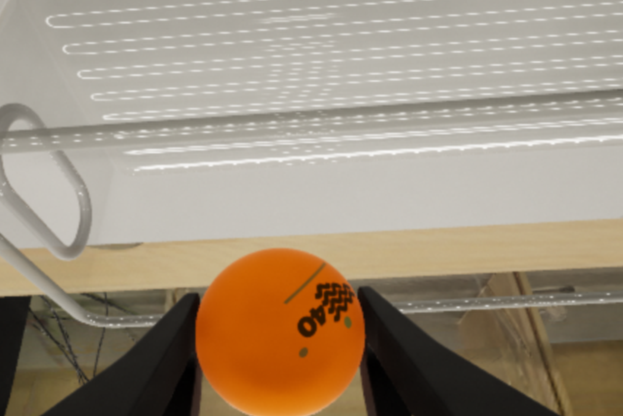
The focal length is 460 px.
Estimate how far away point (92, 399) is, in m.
0.066
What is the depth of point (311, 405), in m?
0.098
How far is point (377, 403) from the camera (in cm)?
10.1
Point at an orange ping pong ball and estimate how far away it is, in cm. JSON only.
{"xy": [289, 353], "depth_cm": 9.2}
